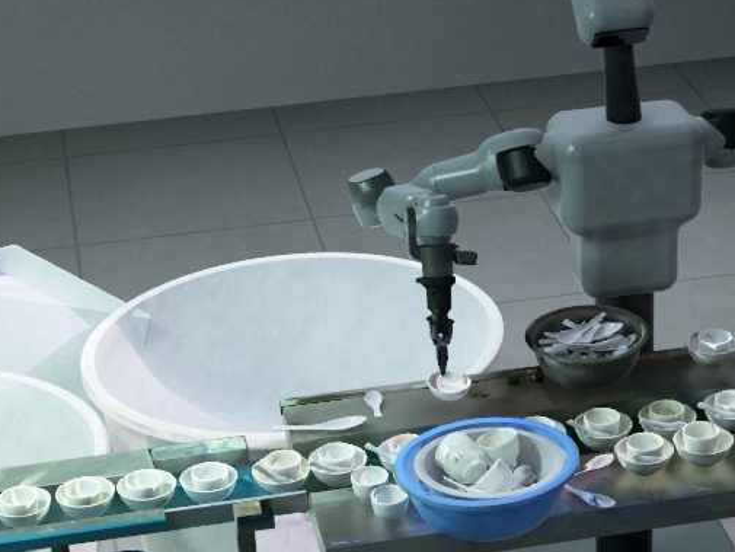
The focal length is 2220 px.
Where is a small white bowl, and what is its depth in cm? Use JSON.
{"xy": [451, 388], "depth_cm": 442.7}
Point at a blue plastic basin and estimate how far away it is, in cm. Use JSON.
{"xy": [507, 519], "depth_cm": 398.4}
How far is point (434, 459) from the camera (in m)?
4.173
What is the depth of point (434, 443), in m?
4.179
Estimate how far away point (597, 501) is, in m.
4.149
